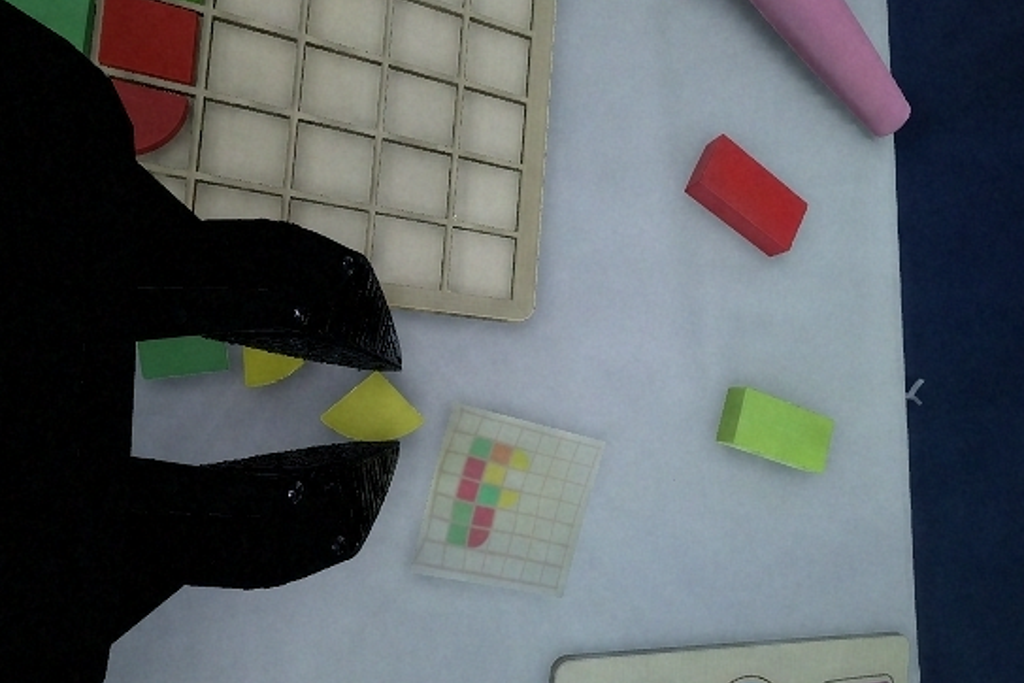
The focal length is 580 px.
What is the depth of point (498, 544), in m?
0.240
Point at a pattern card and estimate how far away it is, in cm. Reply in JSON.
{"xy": [502, 506], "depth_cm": 24.1}
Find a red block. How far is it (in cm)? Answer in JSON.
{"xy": [753, 197], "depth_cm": 28.0}
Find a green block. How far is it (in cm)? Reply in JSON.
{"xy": [789, 434], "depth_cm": 28.4}
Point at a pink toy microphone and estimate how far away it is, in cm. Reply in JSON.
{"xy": [792, 8], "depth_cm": 27.7}
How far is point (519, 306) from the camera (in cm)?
24.0
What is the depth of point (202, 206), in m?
0.199
